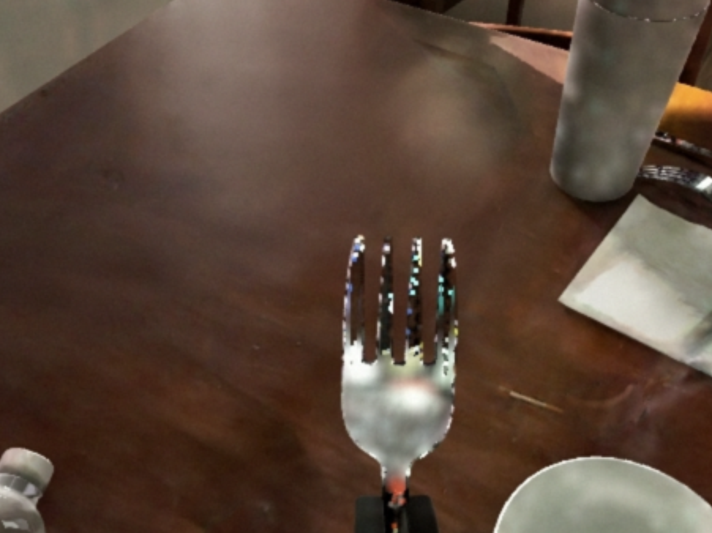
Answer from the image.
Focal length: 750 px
<question>What is the true 3D distance from the white napkin at (678, 279) to the silver fork at (404, 418), in centimeters?</question>
<answer>~45.4 centimeters</answer>
<question>Need the closer of the spot at pixel (701, 204) and the spot at pixel (333, 104) to the camera.</question>
<answer>The spot at pixel (701, 204)</answer>
<question>How far is the tall grey cup at (644, 67) from where the picture was taken, in centimeters?</question>
<answer>~53.7 centimeters</answer>
<question>what depth is the silver fork at (404, 418) at
Measure in centimeters.</question>
<answer>~18.2 centimeters</answer>
<question>Range to the spot at pixel (160, 40), in centimeters?</question>
<answer>~82.7 centimeters</answer>
<question>Estimate the camera's range to the white napkin at (678, 279). Measure in centimeters.</question>
<answer>~57.1 centimeters</answer>
<question>In terms of distance from the camera, does the spot at pixel (415, 442) exceed the spot at pixel (674, 499)?</question>
<answer>No</answer>
